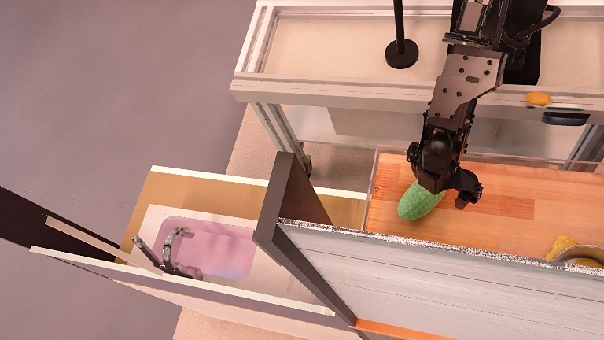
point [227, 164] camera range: 55.1 in
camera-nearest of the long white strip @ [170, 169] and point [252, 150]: the long white strip @ [170, 169]
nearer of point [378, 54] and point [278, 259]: point [278, 259]
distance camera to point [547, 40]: 31.4 in
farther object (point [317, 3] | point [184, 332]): point [184, 332]
